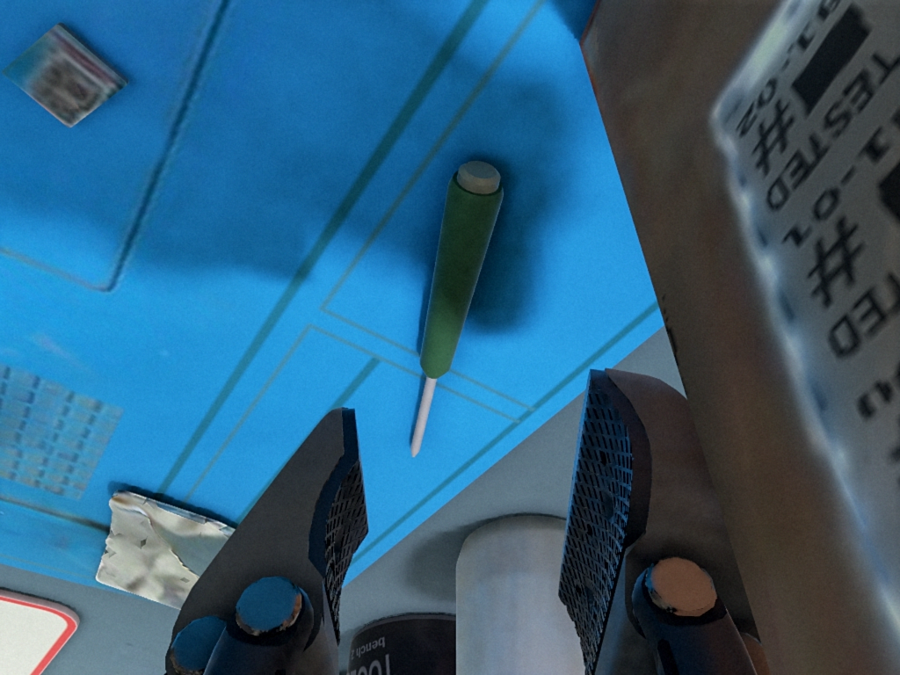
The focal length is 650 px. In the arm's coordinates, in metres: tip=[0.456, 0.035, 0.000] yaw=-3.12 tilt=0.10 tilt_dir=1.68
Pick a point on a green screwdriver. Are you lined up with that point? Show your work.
Green screwdriver: pixel (468, 187)
Where the gripper would land: (466, 300)
Gap right in the image ≈ 0.001 m
Gap up in the image ≈ 0.032 m
Image right, in the arm's axes = (cos(yaw), sin(yaw)) = (cos(-3.12), sin(-3.12)) = (-1.000, -0.022)
Image up, in the arm's axes = (-sin(yaw), cos(yaw)) = (0.022, -1.000)
Move = gap right × image right + gap up × image up = 0.001 × (-1.000, -0.022) + 0.032 × (0.022, -1.000) = (0.000, -0.032) m
New position = tip + move = (0.456, 0.035) + (0.000, -0.032) = (0.456, 0.003) m
Length of the move = √(0.000² + (-0.032)²) = 0.032 m
Lined up (within 0.02 m)? 0.032 ≥ 0.02, so no
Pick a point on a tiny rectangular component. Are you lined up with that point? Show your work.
Tiny rectangular component: pixel (62, 74)
Where the gripper would land: (466, 300)
Gap right in the image ≈ -0.080 m
Gap up in the image ≈ 0.054 m
Image right, in the arm's axes = (cos(yaw), sin(yaw)) = (cos(-3.12), sin(-3.12)) = (-1.000, -0.022)
Image up, in the arm's axes = (-sin(yaw), cos(yaw)) = (0.022, -1.000)
Move = gap right × image right + gap up × image up = -0.080 × (-1.000, -0.022) + 0.054 × (0.022, -1.000) = (0.081, -0.052) m
New position = tip + move = (0.456, 0.035) + (0.081, -0.052) = (0.537, -0.017) m
Length of the move = √(0.081² + (-0.052)²) = 0.096 m
Lined up (within 0.02 m)? 0.096 ≥ 0.02, so no
